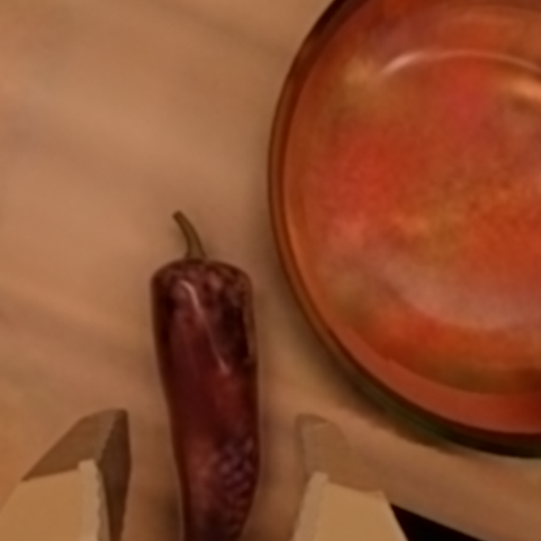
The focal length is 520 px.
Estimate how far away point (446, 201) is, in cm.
23.7
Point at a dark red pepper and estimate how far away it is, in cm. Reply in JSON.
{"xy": [224, 483], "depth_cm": 20.2}
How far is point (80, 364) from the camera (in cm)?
23.2
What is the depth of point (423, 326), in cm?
23.2
